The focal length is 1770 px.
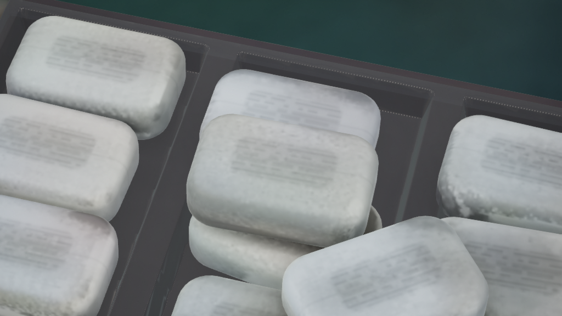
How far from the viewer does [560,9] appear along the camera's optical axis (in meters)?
2.06

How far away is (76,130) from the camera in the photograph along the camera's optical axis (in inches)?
36.15

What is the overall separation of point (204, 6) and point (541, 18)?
0.39m

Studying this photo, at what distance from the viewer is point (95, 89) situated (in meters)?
0.94

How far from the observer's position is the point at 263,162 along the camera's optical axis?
2.862ft

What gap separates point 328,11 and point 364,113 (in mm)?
1122

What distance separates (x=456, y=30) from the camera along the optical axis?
203.1 centimetres

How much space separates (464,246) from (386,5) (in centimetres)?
122.7

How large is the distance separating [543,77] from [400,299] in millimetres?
1201

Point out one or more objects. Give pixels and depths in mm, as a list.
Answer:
- white case [247,157]: 874 mm

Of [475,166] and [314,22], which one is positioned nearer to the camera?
[475,166]

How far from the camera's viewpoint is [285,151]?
0.88 metres

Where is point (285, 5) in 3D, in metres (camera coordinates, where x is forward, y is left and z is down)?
(2.049, -0.005, -0.176)

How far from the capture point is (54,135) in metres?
0.92

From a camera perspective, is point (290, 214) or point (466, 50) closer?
point (290, 214)

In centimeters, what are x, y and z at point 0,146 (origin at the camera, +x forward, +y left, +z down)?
(90.9, 14.4, -0.6)

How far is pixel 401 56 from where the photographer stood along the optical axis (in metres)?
2.00

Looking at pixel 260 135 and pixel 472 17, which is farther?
pixel 472 17
